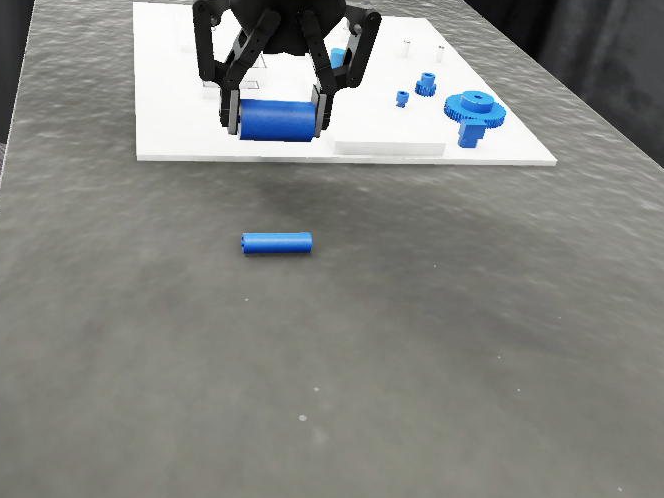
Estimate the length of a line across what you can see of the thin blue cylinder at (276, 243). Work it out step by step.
Actual span ≈ 5.0 cm
Opposite edges: (241, 243), (312, 243)
Span in the image = 312 − 241 = 71 px
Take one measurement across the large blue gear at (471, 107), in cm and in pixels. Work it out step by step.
Actual span ≈ 6.1 cm
Opposite edges: (445, 102), (505, 114)
Span in the image = √((505 − 445)² + (114 − 102)²) = 61 px
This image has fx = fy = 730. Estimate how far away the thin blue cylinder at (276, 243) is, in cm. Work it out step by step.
Distance from the camera = focal length × actual span / span in the image = 730 × 5.0 / 71 = 51.4 cm
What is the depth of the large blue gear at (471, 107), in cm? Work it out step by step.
Distance from the camera = focal length × actual span / span in the image = 730 × 6.1 / 61 = 73.0 cm
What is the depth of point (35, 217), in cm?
52.4
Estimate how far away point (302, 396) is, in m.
0.415
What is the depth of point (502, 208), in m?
0.610
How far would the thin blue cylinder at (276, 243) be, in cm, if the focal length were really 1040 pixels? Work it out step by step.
Distance from the camera = focal length × actual span / span in the image = 1040 × 5.0 / 71 = 73.2 cm
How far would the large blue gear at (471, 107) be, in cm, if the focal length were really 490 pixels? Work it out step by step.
Distance from the camera = focal length × actual span / span in the image = 490 × 6.1 / 61 = 49.0 cm
